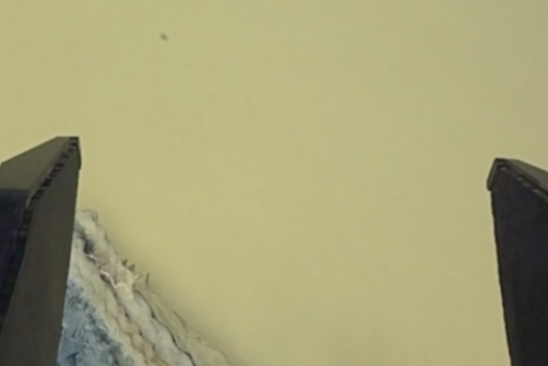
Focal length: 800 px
- State the lateral offset of the spot at (187, 44) with respect to the gripper tips. [m] Positive means right.
= -0.022
- What's the sideways correction so the jaws line up with the spot at (434, 68), in m? Count right as positive.
= +0.070
- How far must the fingertips go to be at the spot at (351, 257), in m?
= 0.130
- How far must the end effector move forward until its tips are level with the spot at (434, 68), in m?
= 0.168
